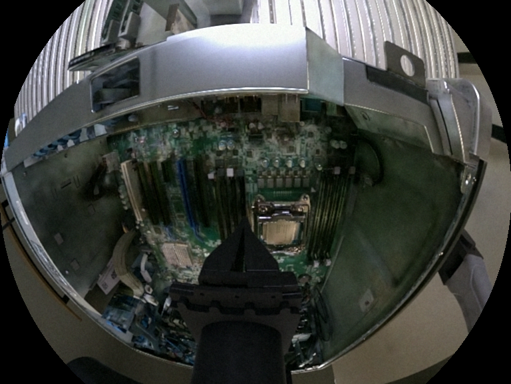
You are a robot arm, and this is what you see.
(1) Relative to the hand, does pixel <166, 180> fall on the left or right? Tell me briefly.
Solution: Going by the photo, left.
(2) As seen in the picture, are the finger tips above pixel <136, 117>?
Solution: No.
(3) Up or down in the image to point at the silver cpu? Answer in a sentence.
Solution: Go down to aim at the silver cpu.
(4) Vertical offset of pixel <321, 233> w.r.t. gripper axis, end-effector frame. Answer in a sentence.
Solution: That's 4.4 cm down, gripper frame.
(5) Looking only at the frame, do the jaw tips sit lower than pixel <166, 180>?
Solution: Yes.
